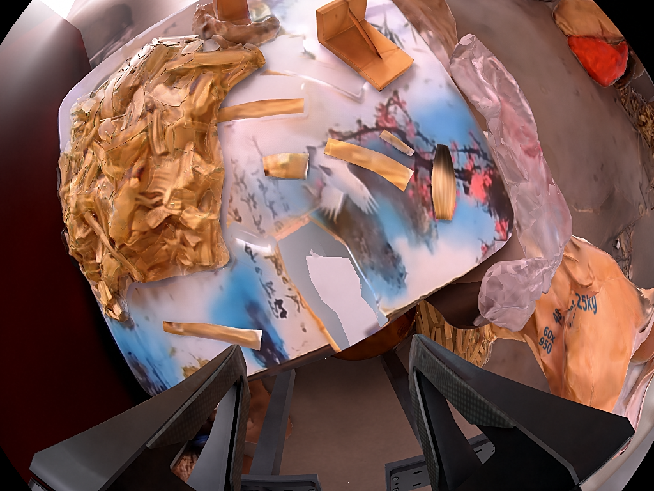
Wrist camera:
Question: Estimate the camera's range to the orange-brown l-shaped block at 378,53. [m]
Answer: 0.260

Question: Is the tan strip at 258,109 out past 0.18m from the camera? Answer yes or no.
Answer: Yes

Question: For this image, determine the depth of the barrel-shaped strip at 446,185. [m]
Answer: 0.286

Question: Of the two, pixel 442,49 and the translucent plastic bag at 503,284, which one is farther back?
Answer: pixel 442,49

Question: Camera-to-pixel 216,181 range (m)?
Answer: 0.276

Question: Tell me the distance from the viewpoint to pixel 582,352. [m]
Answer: 0.272

